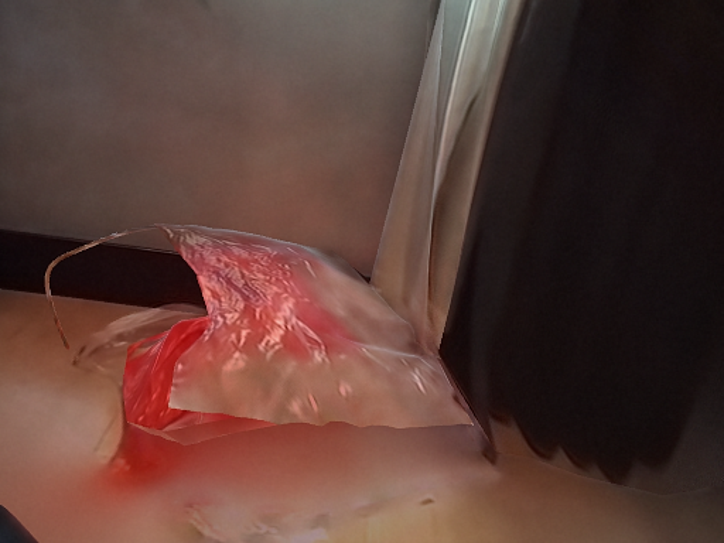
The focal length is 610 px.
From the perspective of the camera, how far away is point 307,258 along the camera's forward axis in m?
0.770

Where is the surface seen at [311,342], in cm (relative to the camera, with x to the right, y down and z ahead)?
(-5.1, 7.2, 61.8)

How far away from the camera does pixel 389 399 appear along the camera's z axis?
0.648m

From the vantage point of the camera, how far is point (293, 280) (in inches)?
27.24

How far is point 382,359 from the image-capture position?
0.680m

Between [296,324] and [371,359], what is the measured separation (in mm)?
95

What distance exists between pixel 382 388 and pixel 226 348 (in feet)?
0.574

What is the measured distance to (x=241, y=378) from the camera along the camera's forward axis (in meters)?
0.556

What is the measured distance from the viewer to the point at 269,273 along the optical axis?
2.234 ft

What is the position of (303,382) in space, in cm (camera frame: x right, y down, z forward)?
(-5.6, 10.5, 58.1)

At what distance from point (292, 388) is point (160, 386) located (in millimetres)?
198

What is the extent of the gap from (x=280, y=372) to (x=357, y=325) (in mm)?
187

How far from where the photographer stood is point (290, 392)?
572 millimetres

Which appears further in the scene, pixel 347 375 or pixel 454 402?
pixel 454 402

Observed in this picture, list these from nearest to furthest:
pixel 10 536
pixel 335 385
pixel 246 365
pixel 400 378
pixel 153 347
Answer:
pixel 10 536
pixel 246 365
pixel 335 385
pixel 400 378
pixel 153 347

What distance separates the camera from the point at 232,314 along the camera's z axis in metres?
0.595

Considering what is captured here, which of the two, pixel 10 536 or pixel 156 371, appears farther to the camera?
pixel 156 371
